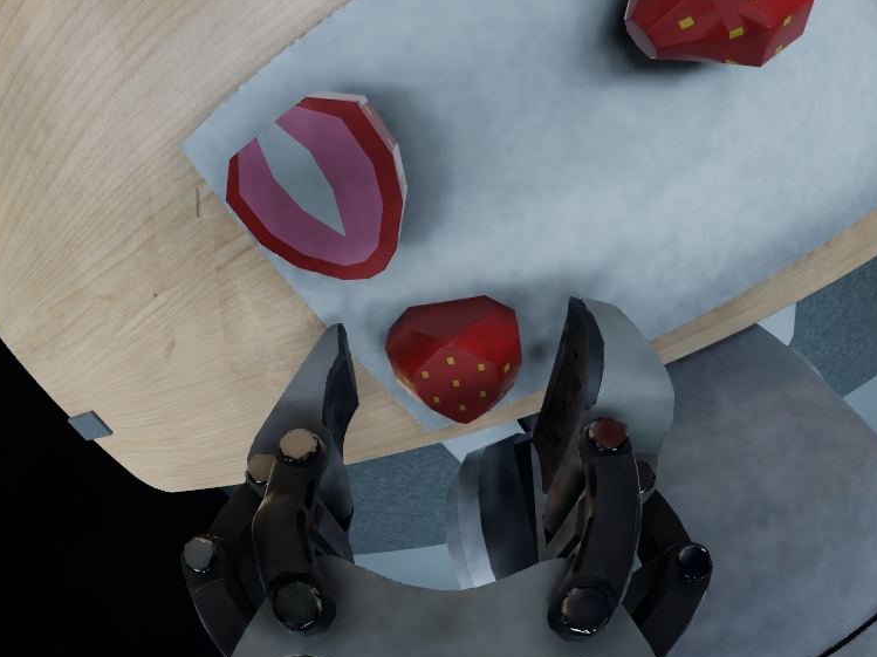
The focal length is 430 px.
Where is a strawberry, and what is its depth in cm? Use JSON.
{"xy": [454, 383], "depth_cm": 12.1}
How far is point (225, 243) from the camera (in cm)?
13.0
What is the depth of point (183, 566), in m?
0.061
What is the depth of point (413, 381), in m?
0.121
